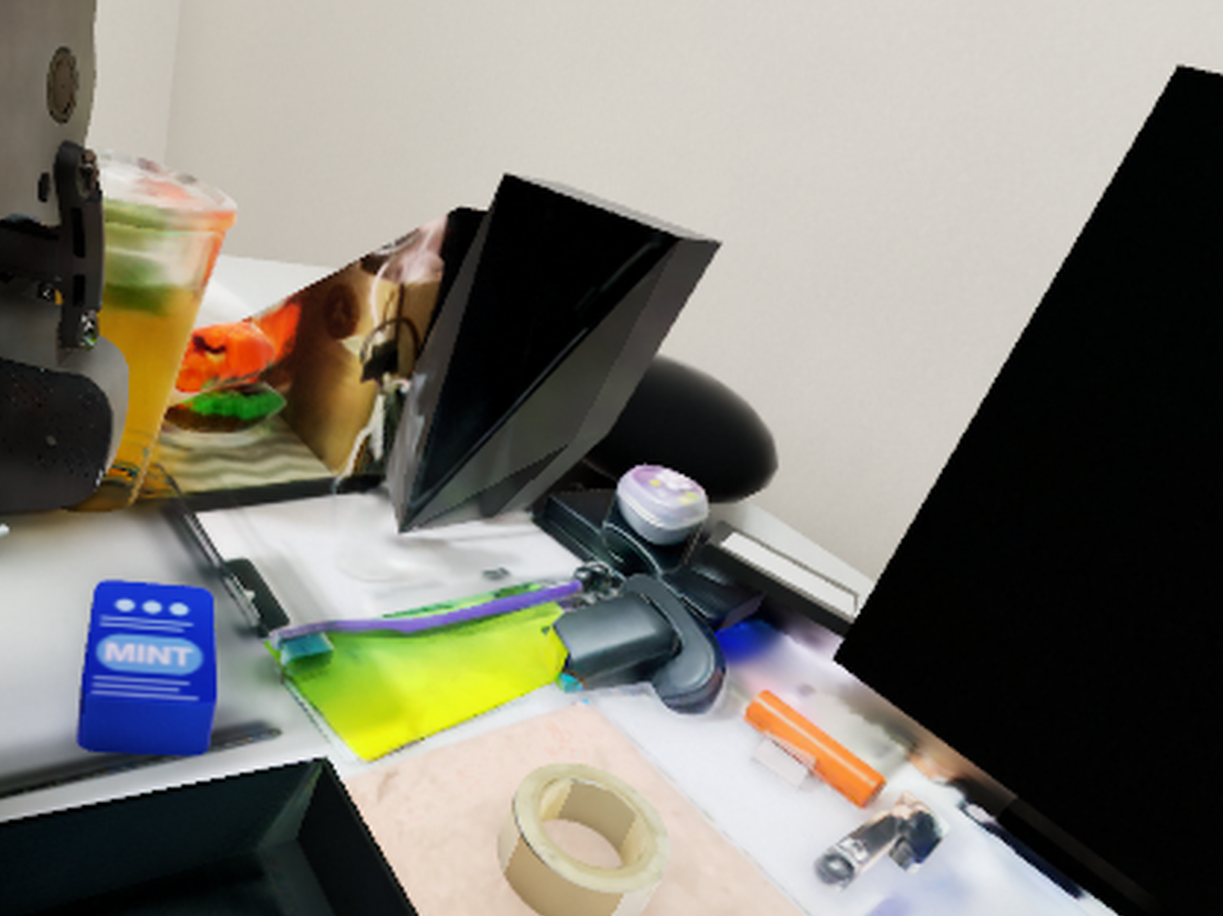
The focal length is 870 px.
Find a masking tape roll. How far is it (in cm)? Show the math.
Pixel: (525, 861)
Endpoints: (507, 810), (658, 885)
Size in pixels = sqrt((658 - 507)**2 + (885 - 810)**2) = 169 px
Actual size ~ 5.5 cm
Distance = focal length * actual size / size in pixels = 870 * 5.5 / 169 = 28.3 cm
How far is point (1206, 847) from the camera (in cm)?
35.6
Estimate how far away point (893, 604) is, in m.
0.437
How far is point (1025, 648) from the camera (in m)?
0.396
